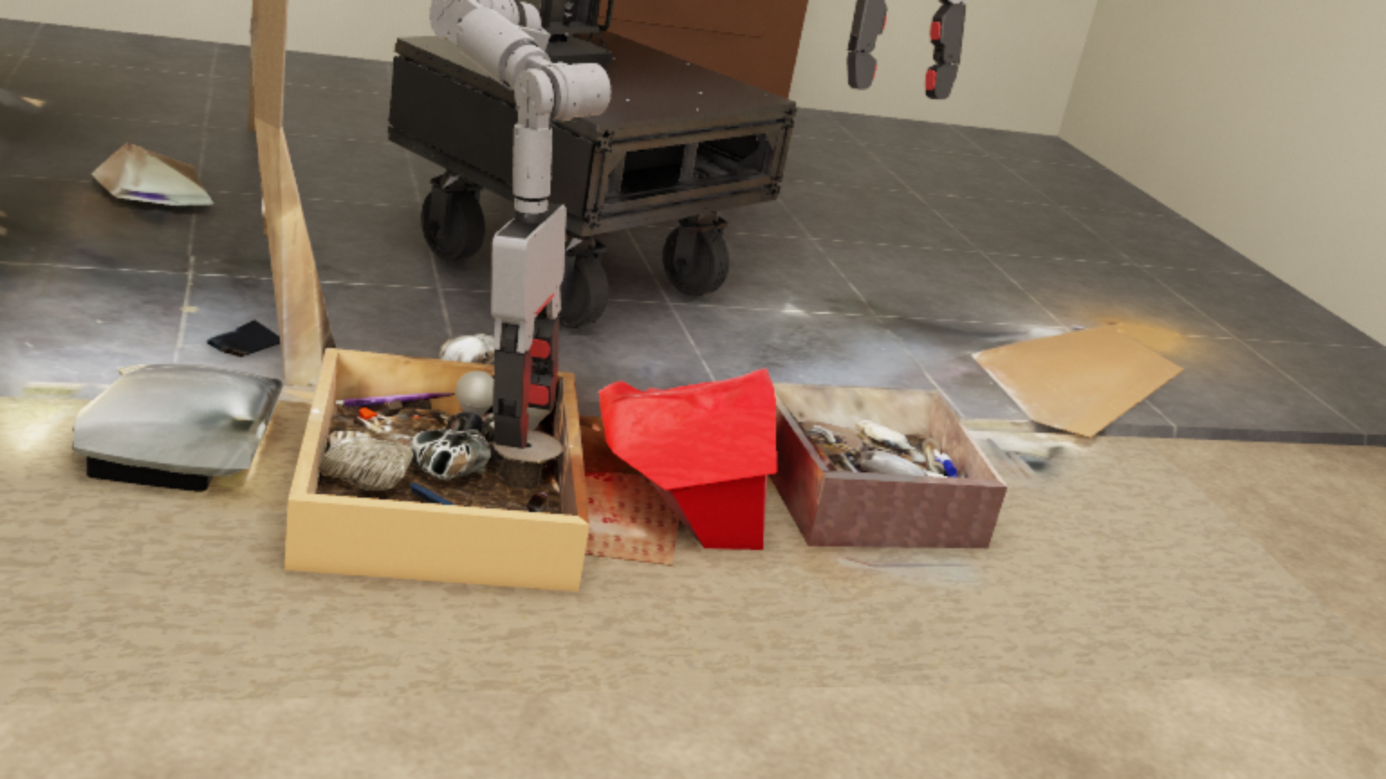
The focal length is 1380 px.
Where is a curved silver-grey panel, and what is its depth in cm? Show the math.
Pixel: (215, 421)
Endpoints: (77, 412), (263, 436)
Span in the image = √((263 − 77)² + (436 − 412)²) = 188 px
True span ≈ 24.4 cm
Distance = focal length × true span ÷ span in the image = 1380 × 24.4 ÷ 188 = 179.1 cm
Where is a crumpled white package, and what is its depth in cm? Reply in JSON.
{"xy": [179, 179], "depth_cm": 266.9}
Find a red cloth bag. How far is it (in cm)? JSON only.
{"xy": [675, 437], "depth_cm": 188.1}
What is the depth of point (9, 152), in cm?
271.1
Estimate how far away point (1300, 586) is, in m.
2.081
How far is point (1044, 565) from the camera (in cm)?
200.5
